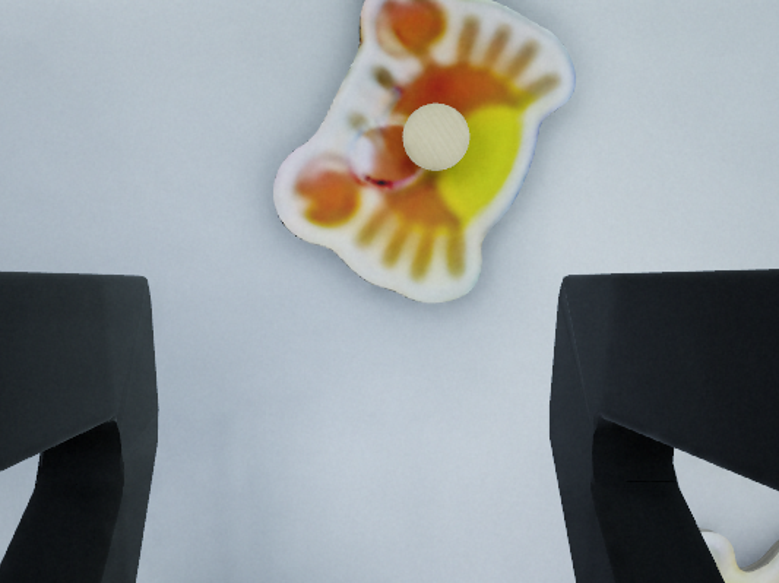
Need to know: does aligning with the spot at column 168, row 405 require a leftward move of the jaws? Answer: yes
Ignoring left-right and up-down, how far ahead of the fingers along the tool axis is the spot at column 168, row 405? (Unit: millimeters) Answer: 100 mm
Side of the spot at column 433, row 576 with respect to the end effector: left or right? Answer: right
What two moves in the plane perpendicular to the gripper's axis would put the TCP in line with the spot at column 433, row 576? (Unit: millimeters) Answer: 17 mm to the right / 89 mm down
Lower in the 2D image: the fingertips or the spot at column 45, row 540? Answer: the spot at column 45, row 540
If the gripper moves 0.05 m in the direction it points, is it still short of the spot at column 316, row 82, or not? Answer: yes
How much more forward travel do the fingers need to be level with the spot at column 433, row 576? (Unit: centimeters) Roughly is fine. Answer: 9 cm
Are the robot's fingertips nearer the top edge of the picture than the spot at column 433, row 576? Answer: yes
